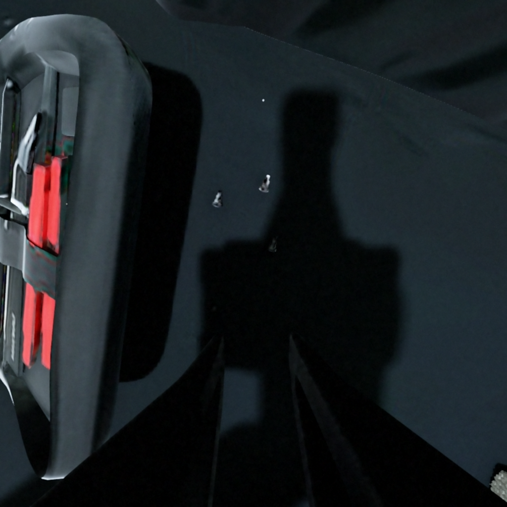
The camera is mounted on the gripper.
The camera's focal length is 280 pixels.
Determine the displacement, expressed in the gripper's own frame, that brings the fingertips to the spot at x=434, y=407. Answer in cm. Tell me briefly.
It's 10.5cm right, 7.2cm down and 2.4cm forward.
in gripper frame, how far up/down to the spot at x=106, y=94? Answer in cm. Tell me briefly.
The gripper should go 8.7cm up.
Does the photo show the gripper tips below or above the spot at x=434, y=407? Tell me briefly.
In the photo, the gripper tips are above the spot at x=434, y=407.
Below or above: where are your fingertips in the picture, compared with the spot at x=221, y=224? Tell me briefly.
In the picture, the fingertips are below the spot at x=221, y=224.
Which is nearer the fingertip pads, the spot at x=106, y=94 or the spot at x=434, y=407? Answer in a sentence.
If you compare the spot at x=106, y=94 and the spot at x=434, y=407, the one nearest the gripper jaws is the spot at x=106, y=94.
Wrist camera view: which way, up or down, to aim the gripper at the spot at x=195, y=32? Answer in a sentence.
From the wrist cam's viewpoint, getting the tool on the spot at x=195, y=32 means going up.
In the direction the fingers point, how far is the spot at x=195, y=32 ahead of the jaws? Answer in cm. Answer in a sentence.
The fingertips would come level with the spot at x=195, y=32 after a forward move of 9.0cm.
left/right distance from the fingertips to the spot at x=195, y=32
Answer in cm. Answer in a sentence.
The left-right offset of the spot at x=195, y=32 with respect to the end effector is 2.9cm left.
